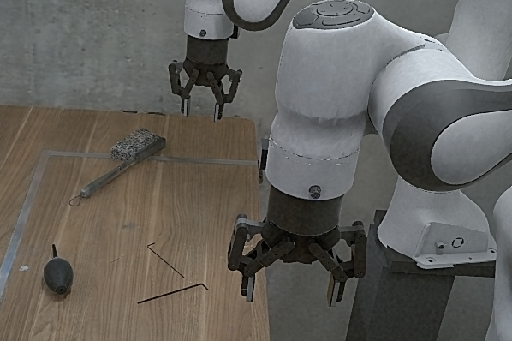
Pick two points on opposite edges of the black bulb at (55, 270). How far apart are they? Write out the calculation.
Actual span ≈ 5.1 cm
Edges: (44, 280), (67, 261)
Span in pixels = √((67 - 44)² + (280 - 261)²) = 30 px
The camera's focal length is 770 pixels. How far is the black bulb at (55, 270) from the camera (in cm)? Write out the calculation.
Distance from the camera = focal length · actual span / span in pixels = 770 · 5.1 / 30 = 130.9 cm
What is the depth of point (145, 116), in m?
1.928
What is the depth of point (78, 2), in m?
1.807
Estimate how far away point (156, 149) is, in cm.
176.8
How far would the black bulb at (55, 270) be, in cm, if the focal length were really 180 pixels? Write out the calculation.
Distance from the camera = focal length · actual span / span in pixels = 180 · 5.1 / 30 = 30.6 cm
